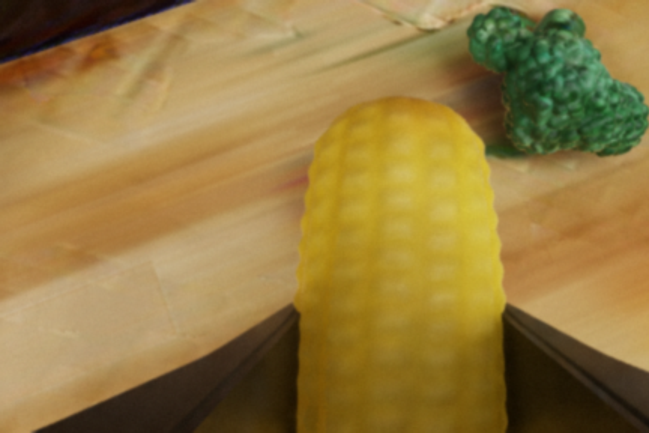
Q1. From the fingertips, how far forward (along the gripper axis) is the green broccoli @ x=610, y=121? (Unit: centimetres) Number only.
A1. 7.3

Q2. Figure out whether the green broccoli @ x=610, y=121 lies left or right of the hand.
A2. right

